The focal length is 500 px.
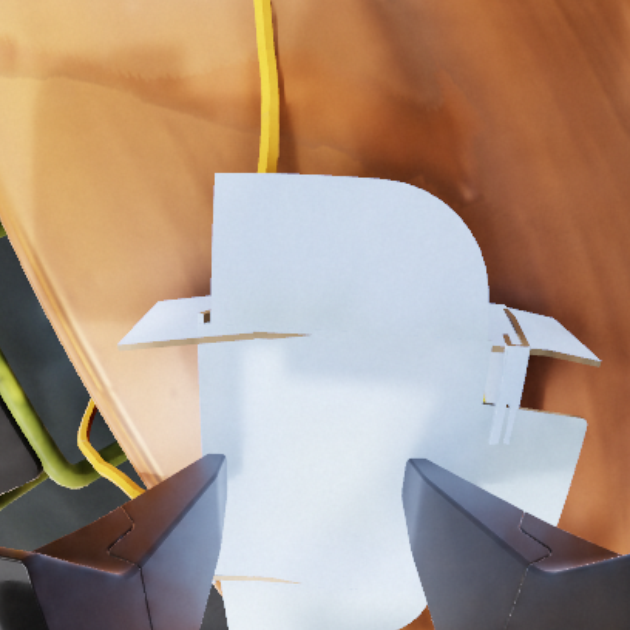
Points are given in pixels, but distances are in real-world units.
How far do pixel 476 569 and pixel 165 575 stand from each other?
0.153 ft

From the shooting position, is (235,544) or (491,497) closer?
(491,497)

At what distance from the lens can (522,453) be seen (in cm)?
10.3

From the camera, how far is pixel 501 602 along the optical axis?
0.193 ft

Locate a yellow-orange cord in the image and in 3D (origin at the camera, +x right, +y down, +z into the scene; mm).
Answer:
[119,476], at (-61, 50, 142)

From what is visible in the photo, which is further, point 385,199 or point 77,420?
point 77,420

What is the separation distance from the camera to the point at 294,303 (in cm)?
9.9

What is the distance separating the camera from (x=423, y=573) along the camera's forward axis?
0.086 m

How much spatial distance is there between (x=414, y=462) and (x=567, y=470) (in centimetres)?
3.9

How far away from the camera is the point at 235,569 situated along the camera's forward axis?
0.114 metres

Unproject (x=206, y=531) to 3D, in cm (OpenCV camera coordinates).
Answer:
(-1.9, 3.8, 8.1)

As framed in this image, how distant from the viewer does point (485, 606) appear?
2.46 inches

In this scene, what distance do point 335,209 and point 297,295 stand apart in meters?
0.019

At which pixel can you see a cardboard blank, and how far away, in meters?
(335, 304), 0.098 meters

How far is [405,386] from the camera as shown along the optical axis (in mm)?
101

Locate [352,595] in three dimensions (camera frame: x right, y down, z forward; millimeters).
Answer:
(10, 73, 115)

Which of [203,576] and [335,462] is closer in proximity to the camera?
[203,576]

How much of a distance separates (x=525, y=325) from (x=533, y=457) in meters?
0.032

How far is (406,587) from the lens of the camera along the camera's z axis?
0.373 ft
